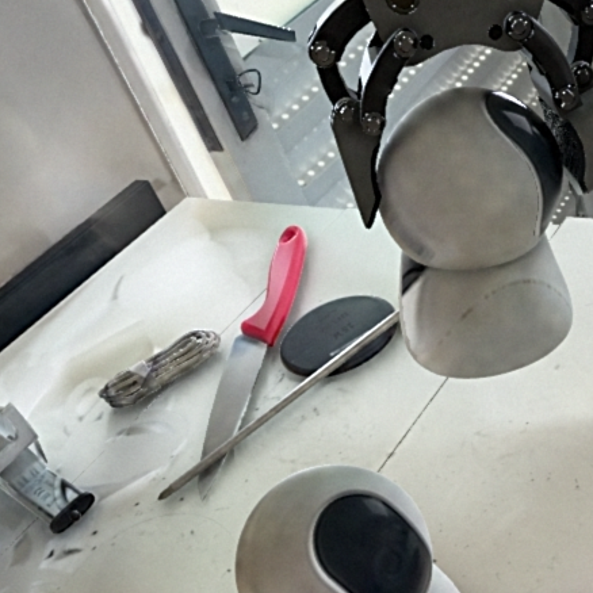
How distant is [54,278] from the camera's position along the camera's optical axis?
839 millimetres

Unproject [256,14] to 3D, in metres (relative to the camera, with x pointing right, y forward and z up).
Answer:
(-0.037, 0.981, 0.302)

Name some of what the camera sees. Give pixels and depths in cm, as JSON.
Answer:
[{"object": "red handled kitchen knife", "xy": [267, 317], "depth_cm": 64.9}, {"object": "bundled grey cord", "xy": [190, 356], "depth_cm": 64.7}]

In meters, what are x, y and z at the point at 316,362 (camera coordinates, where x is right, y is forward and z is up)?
(0.016, 0.597, -0.046)

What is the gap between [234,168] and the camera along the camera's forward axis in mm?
950

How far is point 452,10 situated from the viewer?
0.319 meters

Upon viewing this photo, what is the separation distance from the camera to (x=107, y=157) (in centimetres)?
88.8

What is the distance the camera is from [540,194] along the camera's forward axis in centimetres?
33.6

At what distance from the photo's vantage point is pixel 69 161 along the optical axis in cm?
86.1

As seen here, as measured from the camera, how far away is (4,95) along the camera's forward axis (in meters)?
0.814

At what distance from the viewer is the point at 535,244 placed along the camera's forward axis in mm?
356

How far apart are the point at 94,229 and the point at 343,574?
23.81 inches
